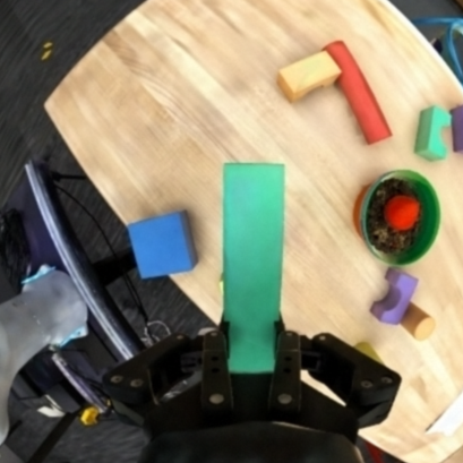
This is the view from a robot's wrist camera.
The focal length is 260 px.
Operator: Give me the fingertip distance to the tan block located at (289, 78). Answer in inches. Answer in a sentence.
Robot: I estimate 10.8 inches.
Operator: Give me the fingertip distance to the small green block located at (431, 131). Answer in inches. Answer in a sentence.
Robot: I estimate 13.4 inches.
Operator: Give me the fingertip distance to the blue block located at (156, 246). Answer in inches. Answer in a sentence.
Robot: I estimate 7.0 inches.
Operator: Give me the fingertip distance to the purple notched block located at (400, 301). Answer in inches. Answer in a sentence.
Robot: I estimate 10.0 inches.
